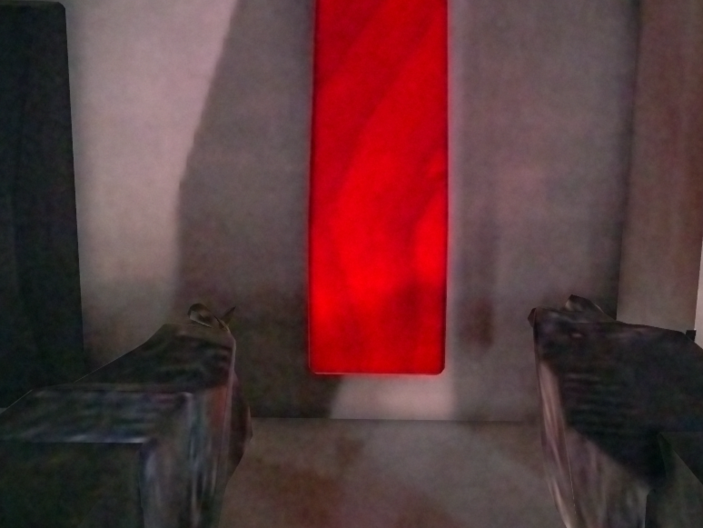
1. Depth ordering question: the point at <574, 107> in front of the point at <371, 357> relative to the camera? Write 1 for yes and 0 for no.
0
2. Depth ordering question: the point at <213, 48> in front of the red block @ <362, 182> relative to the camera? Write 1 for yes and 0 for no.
0
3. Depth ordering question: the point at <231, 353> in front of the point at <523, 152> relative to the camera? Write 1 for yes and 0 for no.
1
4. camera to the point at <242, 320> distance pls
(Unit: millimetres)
137 mm
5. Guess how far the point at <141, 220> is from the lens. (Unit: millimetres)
134 mm
